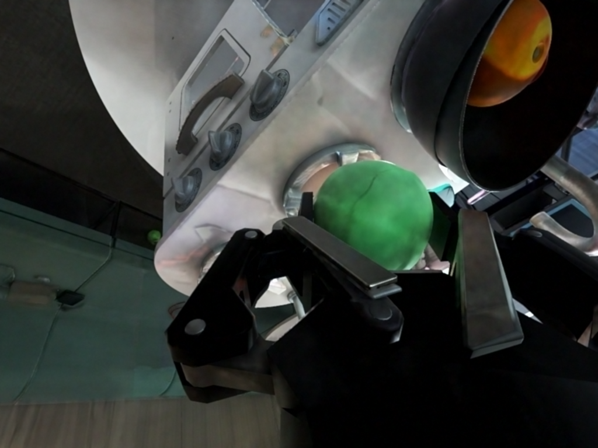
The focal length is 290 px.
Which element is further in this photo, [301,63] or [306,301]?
[301,63]

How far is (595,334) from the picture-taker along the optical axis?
0.256 ft

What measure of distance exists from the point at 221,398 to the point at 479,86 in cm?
26.4

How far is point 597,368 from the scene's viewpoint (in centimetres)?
6.8

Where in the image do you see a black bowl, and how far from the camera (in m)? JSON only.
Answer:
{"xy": [446, 35], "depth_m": 0.202}

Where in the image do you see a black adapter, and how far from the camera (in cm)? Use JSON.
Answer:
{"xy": [68, 296], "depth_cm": 145.8}

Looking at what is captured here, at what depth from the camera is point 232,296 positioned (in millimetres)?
86

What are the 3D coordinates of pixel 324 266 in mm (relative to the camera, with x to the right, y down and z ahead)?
(8, 13, 90)

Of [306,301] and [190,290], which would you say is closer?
[306,301]

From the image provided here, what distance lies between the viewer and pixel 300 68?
26.7 centimetres

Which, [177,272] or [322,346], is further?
[177,272]

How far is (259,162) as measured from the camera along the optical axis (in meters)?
0.290

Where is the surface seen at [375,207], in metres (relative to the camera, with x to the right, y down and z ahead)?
(0.034, -0.007, 0.127)

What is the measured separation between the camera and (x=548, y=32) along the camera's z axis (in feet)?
0.670

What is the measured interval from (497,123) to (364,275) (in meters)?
0.324

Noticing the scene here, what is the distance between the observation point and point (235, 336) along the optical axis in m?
0.074

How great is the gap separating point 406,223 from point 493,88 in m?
0.171

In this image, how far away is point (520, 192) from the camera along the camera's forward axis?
1.448 meters

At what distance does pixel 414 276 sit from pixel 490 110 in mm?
297
